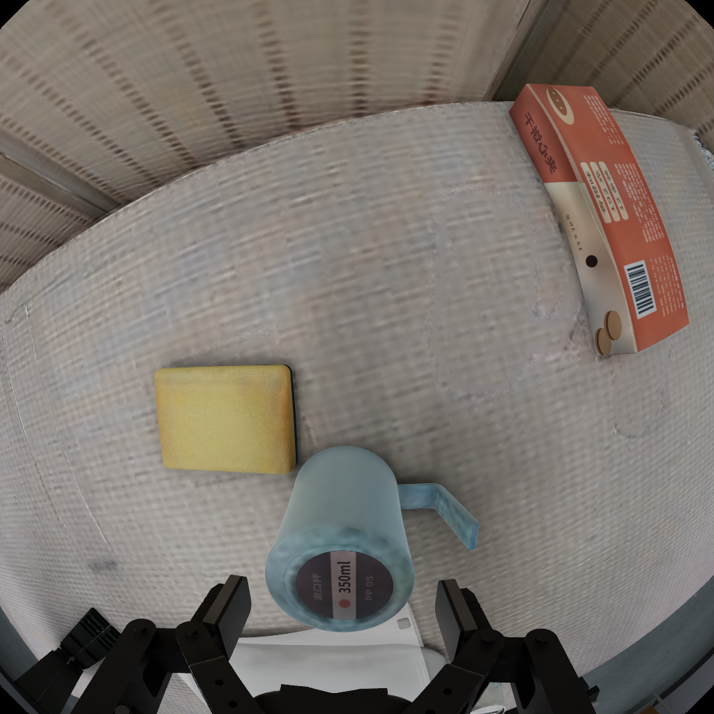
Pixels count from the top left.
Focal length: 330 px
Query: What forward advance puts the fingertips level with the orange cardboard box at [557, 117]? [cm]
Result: 4.6 centimetres.
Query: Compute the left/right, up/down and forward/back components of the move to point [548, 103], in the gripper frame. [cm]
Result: Using the gripper's own axes, the move from the fingertips to point [548, 103] is 15.8 centimetres to the right, 30.9 centimetres up and 4.6 centimetres forward.
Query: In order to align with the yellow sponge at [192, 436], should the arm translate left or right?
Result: left
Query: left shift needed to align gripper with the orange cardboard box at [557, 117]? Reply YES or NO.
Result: NO
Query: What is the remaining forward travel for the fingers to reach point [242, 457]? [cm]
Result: 7.3 centimetres or so.
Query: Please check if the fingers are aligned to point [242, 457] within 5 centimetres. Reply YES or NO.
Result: NO
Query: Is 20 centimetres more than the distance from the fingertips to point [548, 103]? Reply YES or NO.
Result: NO
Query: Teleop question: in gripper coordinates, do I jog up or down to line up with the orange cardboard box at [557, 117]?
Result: The gripper should go up.
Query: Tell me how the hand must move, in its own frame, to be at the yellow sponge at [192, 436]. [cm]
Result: Shift 10.4 centimetres to the left, 5.5 centimetres up and 7.2 centimetres forward.
